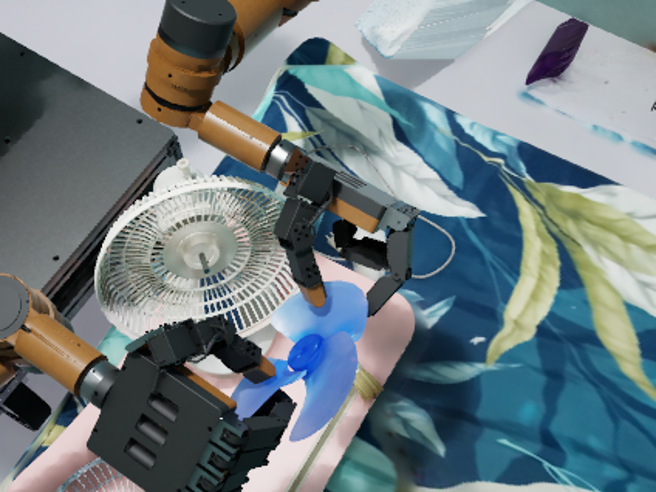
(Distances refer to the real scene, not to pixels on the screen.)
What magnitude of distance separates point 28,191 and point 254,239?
0.41m

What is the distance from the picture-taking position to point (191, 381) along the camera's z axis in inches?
40.31

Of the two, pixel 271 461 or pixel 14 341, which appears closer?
pixel 14 341

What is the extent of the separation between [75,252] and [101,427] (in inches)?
20.27

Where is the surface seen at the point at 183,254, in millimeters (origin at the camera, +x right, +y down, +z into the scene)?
(-186, 11, 1338)

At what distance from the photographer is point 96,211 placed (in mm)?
1544

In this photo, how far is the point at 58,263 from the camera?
4.942 feet

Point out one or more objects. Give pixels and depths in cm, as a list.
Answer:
- dark purple slab (553,54): 210.5 cm
- electric fan (198,266): 135.4 cm
- white angular block (396,28): 198.7 cm

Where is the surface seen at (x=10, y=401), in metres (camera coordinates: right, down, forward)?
(-0.510, 0.250, 1.664)

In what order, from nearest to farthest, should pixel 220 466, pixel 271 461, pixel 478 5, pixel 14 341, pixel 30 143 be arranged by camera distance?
pixel 220 466 < pixel 14 341 < pixel 271 461 < pixel 30 143 < pixel 478 5

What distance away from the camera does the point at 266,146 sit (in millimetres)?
1170

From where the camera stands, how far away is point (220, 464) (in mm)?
1005

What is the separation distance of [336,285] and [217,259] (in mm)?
246

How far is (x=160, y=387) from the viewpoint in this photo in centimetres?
102.3

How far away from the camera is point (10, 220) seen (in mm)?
1543

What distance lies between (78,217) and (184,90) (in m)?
0.46

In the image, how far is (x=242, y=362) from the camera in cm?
108.6

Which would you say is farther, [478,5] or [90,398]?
[478,5]
